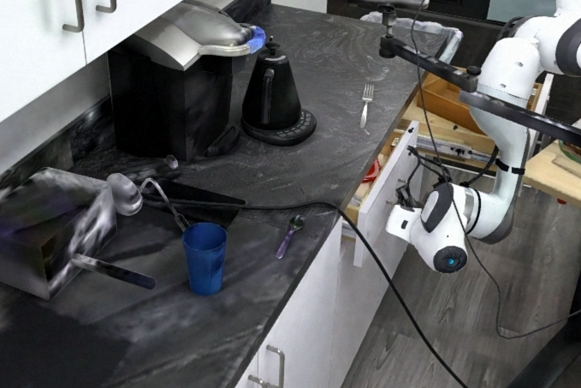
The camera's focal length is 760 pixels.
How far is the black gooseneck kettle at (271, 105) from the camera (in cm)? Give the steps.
Actual size ≈ 15.9 cm
Edge pixels: (271, 65), (271, 129)
Size in the image = 129 - 65 = 64 px
Distance from the camera = focal length · actual size / size in the image = 760 · 15.9 / 64 = 188.8 cm
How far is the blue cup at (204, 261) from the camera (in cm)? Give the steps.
Actual size ≈ 13.2 cm
Edge pixels: (204, 222), (204, 295)
Size in the image = 295 - 222 = 73 px
Distance from the camera = focal length · actual size / size in the image = 760 · 13.2 / 73 = 137.4 cm
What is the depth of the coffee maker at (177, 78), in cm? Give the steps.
Actual size ≈ 37.3 cm
Edge pixels: (157, 157), (197, 0)
Size in the image = √((197 - 157)² + (157 - 0)²) = 162 px
Distance from the camera = focal length · actual size / size in the image = 760 · 37.3 / 162 = 175.0 cm
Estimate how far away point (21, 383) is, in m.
1.22
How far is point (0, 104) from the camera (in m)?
1.03
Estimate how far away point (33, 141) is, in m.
1.63
